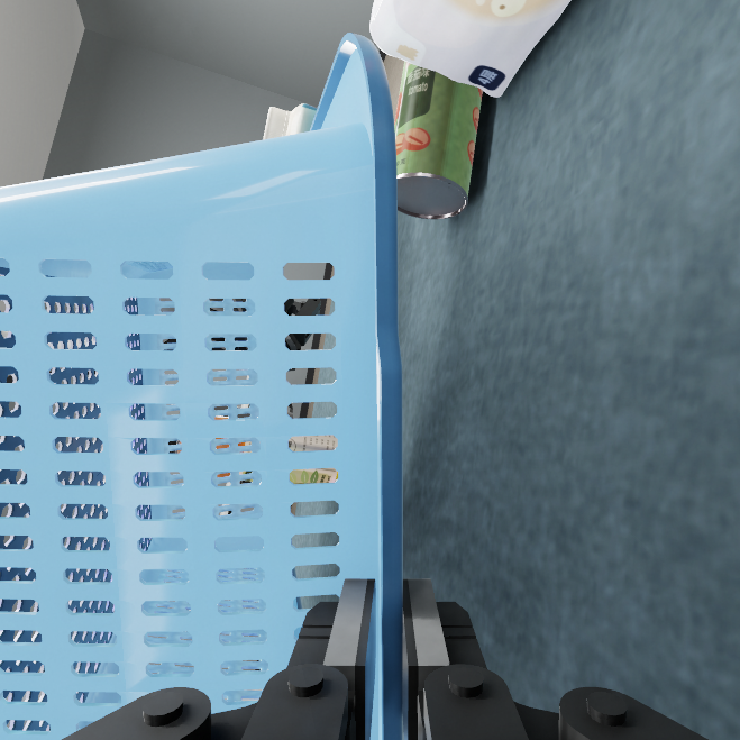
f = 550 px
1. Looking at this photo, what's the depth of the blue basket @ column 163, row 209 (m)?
0.114 m.
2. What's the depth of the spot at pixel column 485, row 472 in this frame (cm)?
33.1 cm.
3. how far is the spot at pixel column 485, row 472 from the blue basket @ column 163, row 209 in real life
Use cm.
26.3 cm.
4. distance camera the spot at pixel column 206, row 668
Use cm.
12.2 cm.
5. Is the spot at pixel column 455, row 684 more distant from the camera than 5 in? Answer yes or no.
No.
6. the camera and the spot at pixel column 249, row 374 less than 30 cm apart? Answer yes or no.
No.
